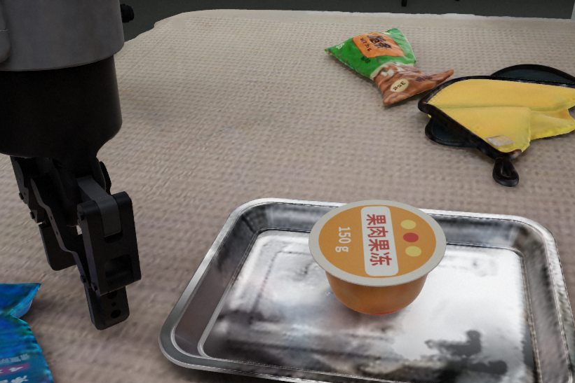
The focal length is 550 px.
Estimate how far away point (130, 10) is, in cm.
30.8
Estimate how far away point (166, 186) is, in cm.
50.9
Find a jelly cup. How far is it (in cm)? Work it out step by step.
Location: (365, 238)
Endpoints: (321, 217), (424, 284)
Size in pixels = √((424 - 321)² + (284 - 217)²) = 123 px
Actual size ≈ 8.3 cm
Distance = focal length × actual size / size in pixels = 550 × 8.3 / 123 = 37.1 cm
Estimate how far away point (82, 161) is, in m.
0.29
